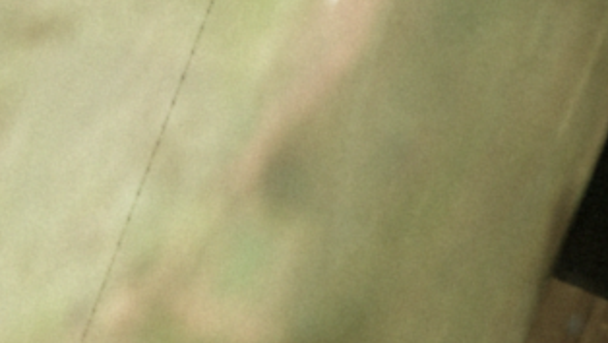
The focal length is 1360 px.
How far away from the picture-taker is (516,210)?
6.4cm

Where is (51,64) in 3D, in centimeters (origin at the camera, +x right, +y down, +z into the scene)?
(-1.2, -0.5, 6.2)

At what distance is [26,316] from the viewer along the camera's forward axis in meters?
0.06

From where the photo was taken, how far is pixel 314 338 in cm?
6.0

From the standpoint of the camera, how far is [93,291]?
6.0 centimetres

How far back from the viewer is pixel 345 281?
0.197 feet

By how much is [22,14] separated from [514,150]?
0.077 ft

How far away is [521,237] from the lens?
0.214 ft

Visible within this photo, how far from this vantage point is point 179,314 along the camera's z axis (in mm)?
59

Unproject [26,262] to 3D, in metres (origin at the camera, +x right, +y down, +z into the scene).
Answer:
(-0.013, 0.004, 0.061)

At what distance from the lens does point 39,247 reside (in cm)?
6.1

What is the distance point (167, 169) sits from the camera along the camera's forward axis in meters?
0.06

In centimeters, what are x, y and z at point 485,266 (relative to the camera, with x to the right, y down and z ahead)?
(0.8, 0.4, 6.4)

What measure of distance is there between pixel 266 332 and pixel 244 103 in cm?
1.0
